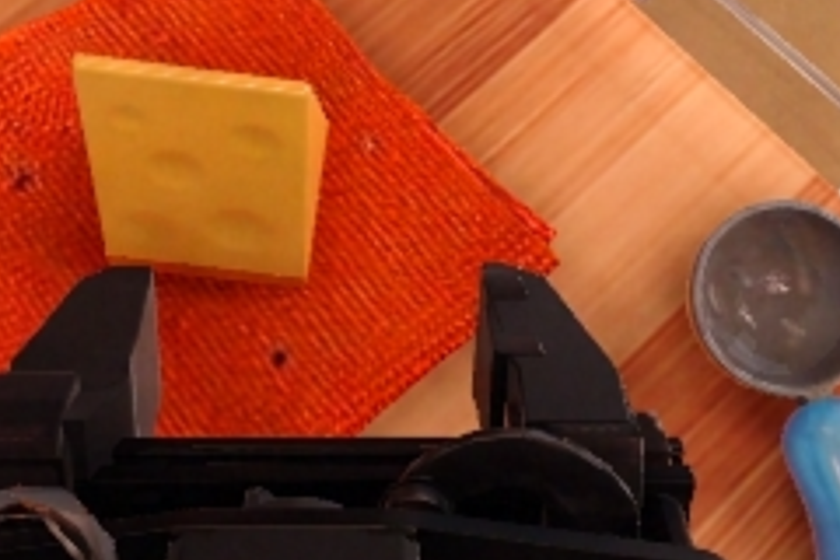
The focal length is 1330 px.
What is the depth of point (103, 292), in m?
0.20
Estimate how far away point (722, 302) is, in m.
0.26
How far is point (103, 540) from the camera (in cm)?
11.9
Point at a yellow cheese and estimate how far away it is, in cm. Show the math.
Pixel: (187, 180)
Opposite edges: (87, 158), (321, 187)
Size in pixels = sqrt((321 - 87)^2 + (187 - 158)^2) = 236 px
Physical size: about 4.2 cm
Depth = focal length * physical size / size in pixels = 1330 * 4.2 / 236 = 23.7 cm
